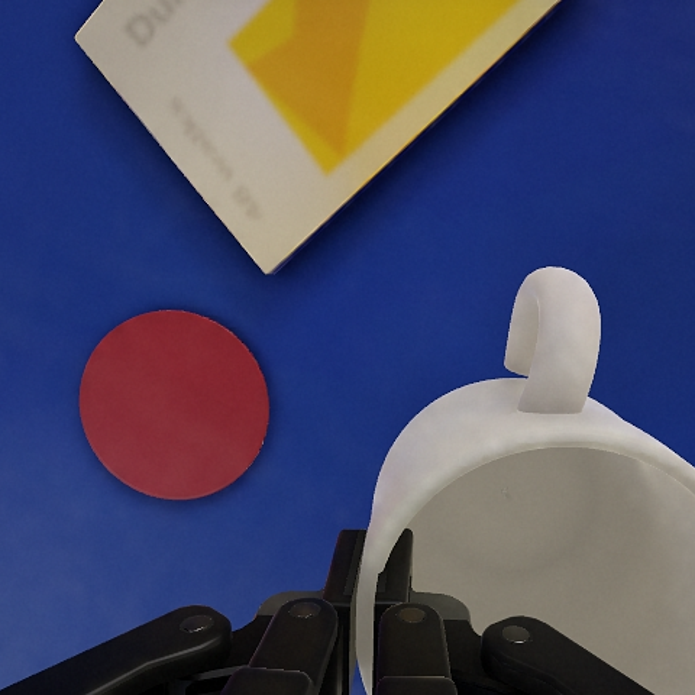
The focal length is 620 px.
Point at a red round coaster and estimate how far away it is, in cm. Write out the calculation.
Pixel: (190, 378)
Endpoints: (79, 404), (269, 404)
Span in the image = 269 - 79 = 190 px
True span ≈ 9.0 cm
Distance = focal length * true span / span in the image = 620 * 9.0 / 190 = 29.4 cm
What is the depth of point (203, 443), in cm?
28.9
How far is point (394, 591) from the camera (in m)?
0.125
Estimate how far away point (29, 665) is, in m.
0.310
